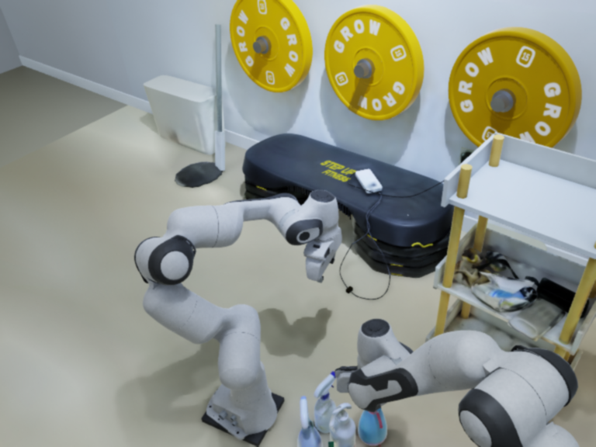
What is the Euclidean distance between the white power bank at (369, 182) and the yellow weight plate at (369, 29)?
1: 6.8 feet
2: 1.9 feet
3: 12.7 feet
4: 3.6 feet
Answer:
2
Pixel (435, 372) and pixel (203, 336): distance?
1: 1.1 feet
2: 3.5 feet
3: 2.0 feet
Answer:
3
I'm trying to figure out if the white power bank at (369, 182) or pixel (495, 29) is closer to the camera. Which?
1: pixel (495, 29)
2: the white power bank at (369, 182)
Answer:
1
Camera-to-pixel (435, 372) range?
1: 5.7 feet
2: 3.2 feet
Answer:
2
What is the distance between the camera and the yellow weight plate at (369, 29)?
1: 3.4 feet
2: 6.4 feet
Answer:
2
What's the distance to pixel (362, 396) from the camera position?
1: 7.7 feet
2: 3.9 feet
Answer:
2
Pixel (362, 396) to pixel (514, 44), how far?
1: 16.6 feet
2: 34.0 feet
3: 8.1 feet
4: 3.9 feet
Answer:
4
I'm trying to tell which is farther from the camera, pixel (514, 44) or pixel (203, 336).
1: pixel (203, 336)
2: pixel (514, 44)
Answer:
2
